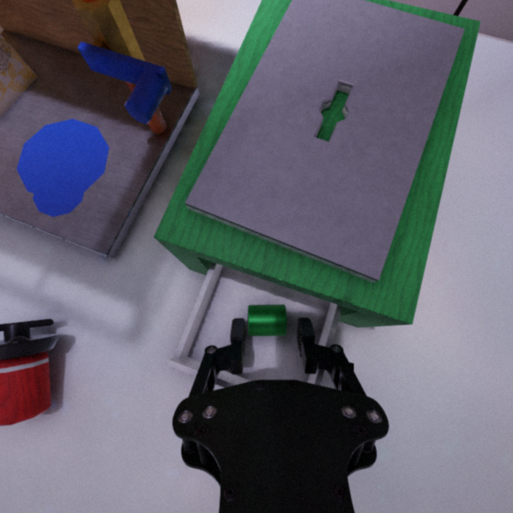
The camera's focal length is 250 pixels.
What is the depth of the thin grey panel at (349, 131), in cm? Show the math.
True size ≈ 11.0 cm
Edges: (241, 95), (421, 156)
Size in pixels = sqrt((421 - 241)^2 + (156 - 95)^2) = 190 px
Distance from the camera = focal length * true size / size in pixels = 250 * 11.0 / 190 = 14.5 cm
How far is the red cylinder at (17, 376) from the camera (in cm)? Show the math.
True size ≈ 6.7 cm
Edges: (11, 322), (22, 421)
Size in pixels = sqrt((22 - 11)^2 + (421 - 322)^2) = 100 px
Distance from the camera = focal length * true size / size in pixels = 250 * 6.7 / 100 = 16.8 cm
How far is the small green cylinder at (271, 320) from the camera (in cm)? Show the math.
True size ≈ 2.7 cm
Edges: (247, 320), (286, 320)
Size in pixels = 286 - 247 = 39 px
Distance from the camera = focal length * true size / size in pixels = 250 * 2.7 / 39 = 17.3 cm
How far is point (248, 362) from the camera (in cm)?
18.8
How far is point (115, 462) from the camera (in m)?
0.186
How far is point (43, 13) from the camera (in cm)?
22.4
